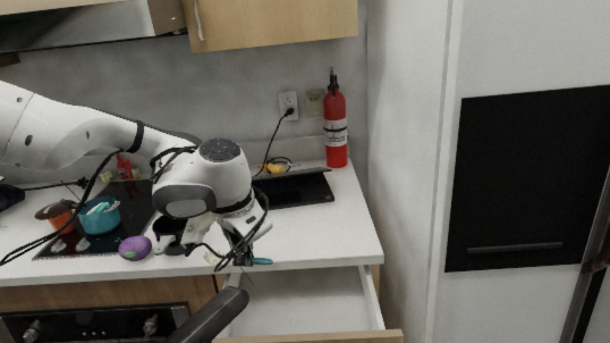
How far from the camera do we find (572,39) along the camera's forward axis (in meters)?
0.58

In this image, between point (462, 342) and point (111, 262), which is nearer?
point (462, 342)

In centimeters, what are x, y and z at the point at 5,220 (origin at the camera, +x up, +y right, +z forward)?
(-17.5, -106.4, 122.9)

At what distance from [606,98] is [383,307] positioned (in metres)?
1.02

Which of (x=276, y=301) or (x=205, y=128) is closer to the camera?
(x=276, y=301)

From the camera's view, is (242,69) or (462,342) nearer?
(462,342)

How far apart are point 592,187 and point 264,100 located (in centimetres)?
102.0

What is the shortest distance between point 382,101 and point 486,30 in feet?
1.83

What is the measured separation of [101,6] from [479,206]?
2.710 ft

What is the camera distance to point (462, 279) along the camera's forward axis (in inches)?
30.34

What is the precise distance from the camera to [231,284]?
1.01 m

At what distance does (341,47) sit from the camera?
4.327ft

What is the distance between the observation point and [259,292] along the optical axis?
3.481ft

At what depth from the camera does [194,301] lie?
3.339 feet

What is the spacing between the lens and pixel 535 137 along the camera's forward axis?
64.3cm

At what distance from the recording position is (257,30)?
0.96m

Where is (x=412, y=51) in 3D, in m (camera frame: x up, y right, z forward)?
(0.259, 0.230, 0.807)
